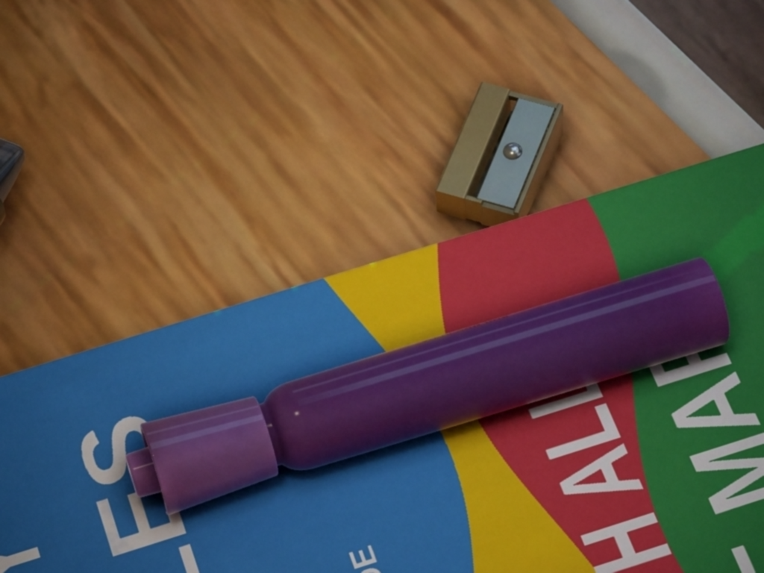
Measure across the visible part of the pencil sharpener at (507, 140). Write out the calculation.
True span ≈ 3.2 cm
Edge pixels: (474, 220), (527, 95)
Apparent span = sqrt((527 - 474)^2 + (220 - 95)^2) = 136 px
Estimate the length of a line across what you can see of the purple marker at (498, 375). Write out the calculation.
True span ≈ 1.8 cm
Edge pixels: (482, 322), (508, 409)
Apparent span = sqrt((508 - 482)^2 + (409 - 322)^2) = 91 px
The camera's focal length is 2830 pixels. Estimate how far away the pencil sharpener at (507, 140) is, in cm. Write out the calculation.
Distance from the camera = focal length * true span / apparent span = 2830 * 3.2 / 136 = 66.6 cm
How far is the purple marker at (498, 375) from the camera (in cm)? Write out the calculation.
Distance from the camera = focal length * true span / apparent span = 2830 * 1.8 / 91 = 56.0 cm
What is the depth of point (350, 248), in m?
0.629
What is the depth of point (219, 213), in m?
0.637
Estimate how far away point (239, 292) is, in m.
0.624
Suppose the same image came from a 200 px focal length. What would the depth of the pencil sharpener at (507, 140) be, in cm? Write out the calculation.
Distance from the camera = focal length * true span / apparent span = 200 * 3.2 / 136 = 4.7 cm
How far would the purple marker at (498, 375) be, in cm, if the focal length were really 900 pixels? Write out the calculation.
Distance from the camera = focal length * true span / apparent span = 900 * 1.8 / 91 = 17.8 cm
